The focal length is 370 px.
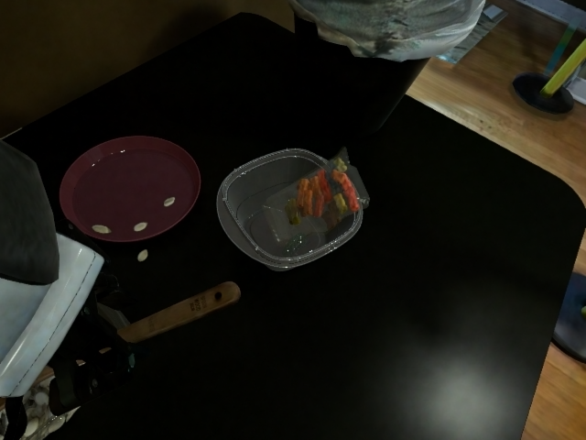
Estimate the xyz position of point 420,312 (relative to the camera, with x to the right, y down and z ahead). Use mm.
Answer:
(170, 123, 491)

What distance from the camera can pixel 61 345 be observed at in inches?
8.91

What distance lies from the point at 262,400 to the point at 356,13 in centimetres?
44.6

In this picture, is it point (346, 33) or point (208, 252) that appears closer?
point (346, 33)

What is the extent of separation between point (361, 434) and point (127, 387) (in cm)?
26.0

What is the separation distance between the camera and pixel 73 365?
0.237 meters

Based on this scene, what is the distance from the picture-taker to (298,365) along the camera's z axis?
435 mm

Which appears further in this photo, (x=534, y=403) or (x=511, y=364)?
(x=534, y=403)

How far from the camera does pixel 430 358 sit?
459 millimetres

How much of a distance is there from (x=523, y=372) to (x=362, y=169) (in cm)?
36.1

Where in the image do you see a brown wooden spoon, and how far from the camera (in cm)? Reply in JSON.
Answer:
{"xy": [146, 330], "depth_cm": 35.0}

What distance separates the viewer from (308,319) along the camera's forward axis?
0.467 meters

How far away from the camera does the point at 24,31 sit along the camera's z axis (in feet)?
1.642

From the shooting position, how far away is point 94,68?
24.25 inches

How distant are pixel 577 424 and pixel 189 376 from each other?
131.7 cm

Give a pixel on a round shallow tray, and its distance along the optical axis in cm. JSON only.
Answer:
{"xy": [121, 182], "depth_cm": 53.5}

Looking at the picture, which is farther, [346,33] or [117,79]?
[117,79]

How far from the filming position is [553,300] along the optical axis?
52.6cm

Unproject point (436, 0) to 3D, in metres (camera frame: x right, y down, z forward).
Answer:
(0.155, -0.237, 0.399)
